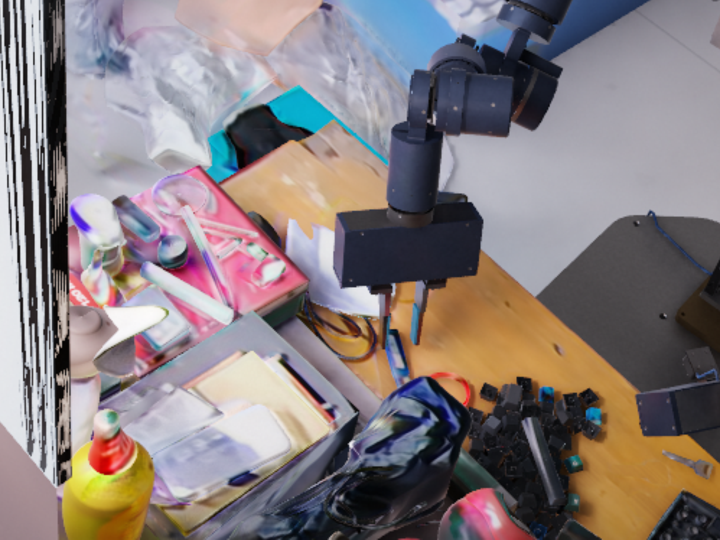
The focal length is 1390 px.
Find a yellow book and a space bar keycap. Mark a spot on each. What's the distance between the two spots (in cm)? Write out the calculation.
Yellow book: at (250, 389), depth ≈ 144.7 cm
Space bar keycap: at (550, 468), depth ≈ 153.7 cm
Offset in the image plane ≈ 33.8 cm
Depth offset = 153.7 − 144.7 = 9.0 cm
Straight-line distance = √(offset in the image plane² + depth offset²) = √(33.8² + 9.0²) = 35.0 cm
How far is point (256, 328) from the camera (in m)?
1.516
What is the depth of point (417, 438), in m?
1.398
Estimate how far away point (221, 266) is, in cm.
159.1
